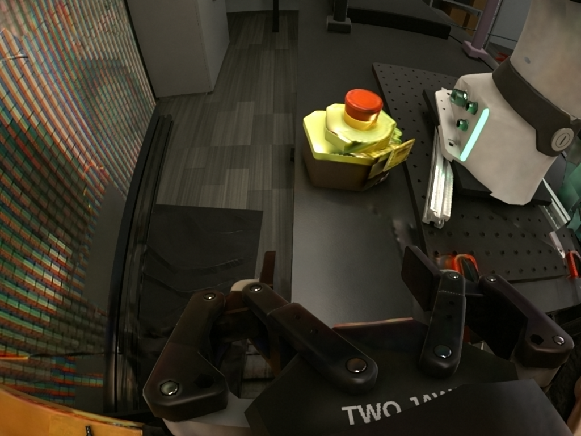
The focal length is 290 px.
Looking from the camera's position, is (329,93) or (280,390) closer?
(280,390)

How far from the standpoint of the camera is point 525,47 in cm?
18.8

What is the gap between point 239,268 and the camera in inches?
49.36

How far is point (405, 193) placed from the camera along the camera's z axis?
1.151 ft

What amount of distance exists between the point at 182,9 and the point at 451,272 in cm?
191.2

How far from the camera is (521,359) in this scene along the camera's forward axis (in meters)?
0.068

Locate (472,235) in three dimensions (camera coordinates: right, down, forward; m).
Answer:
(0.220, 0.022, 0.304)

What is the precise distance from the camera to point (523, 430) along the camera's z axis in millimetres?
26

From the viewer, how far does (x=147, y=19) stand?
1363 millimetres

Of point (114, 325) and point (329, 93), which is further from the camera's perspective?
point (114, 325)

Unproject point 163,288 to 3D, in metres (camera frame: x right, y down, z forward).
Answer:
(-0.569, 0.315, 1.190)

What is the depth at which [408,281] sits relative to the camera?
0.502 ft

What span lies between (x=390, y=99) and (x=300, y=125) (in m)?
0.167

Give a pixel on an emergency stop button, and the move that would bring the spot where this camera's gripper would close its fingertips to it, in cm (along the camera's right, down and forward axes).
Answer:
[363,138], offset (4.7, -10.6, 11.9)

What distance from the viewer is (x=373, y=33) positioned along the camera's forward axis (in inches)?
25.19

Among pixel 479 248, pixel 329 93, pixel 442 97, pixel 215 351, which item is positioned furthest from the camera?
pixel 329 93

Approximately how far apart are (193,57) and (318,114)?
175.3 centimetres

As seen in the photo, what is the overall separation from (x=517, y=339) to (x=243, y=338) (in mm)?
120
